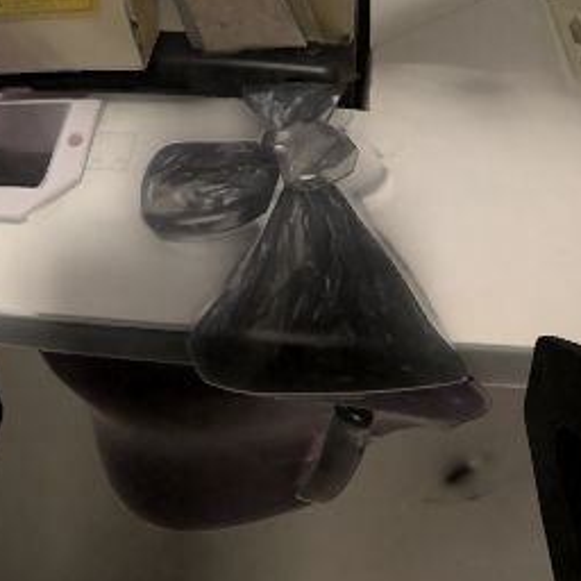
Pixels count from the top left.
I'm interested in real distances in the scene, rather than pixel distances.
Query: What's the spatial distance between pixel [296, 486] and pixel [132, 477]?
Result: Around 5.0 inches
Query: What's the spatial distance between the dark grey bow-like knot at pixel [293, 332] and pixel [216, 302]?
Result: Around 1.2 inches
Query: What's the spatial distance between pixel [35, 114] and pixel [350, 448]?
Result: Around 9.6 inches
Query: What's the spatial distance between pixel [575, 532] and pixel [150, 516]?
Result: Around 16.2 inches
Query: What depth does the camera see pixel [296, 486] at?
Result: Around 17.4 inches
